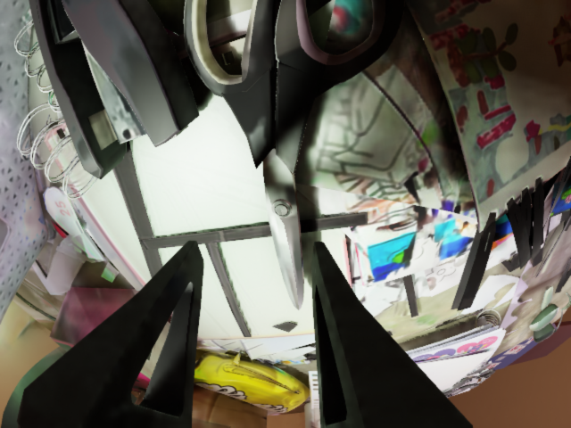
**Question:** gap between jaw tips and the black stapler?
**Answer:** approx. 89 mm

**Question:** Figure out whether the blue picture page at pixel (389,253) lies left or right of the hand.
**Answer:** right

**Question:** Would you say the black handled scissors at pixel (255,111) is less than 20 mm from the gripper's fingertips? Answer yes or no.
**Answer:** no

